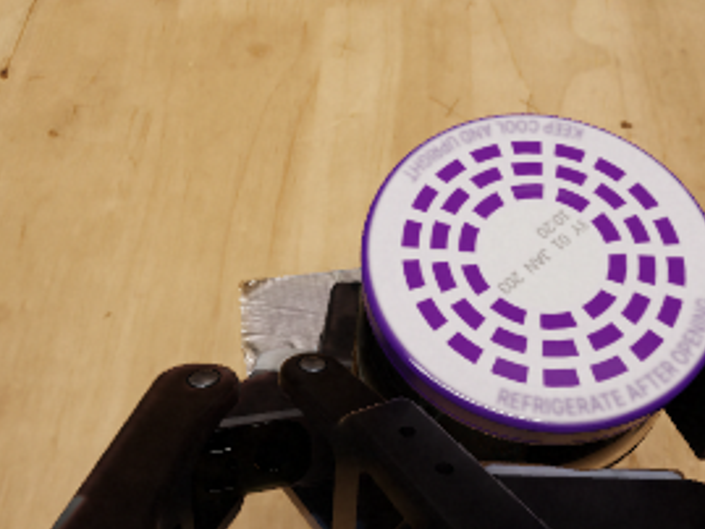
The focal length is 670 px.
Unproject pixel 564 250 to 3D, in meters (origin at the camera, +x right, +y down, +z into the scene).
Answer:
(0.038, -0.002, 0.119)

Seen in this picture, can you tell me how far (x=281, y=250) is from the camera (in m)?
0.29

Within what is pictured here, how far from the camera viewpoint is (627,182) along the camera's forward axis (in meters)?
0.12

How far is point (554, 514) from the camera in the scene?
0.09 m

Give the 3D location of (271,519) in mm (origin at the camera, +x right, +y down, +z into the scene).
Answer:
(-28, 91, 237)

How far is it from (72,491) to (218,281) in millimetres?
95

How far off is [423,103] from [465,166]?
212 millimetres

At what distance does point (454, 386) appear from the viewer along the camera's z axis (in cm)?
10.6

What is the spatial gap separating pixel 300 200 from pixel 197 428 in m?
0.21

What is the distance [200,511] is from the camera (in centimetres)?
11.7

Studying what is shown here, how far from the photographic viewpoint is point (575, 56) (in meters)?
0.34

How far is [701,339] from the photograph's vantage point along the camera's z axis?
0.356 feet

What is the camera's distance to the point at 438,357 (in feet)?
0.36

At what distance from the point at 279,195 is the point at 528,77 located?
141 millimetres

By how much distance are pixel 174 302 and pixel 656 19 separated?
28.9cm

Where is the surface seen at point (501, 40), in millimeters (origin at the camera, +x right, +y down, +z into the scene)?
(79, -116, 351)

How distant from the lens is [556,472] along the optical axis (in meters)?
0.10

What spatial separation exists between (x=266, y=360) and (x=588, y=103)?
0.26 metres
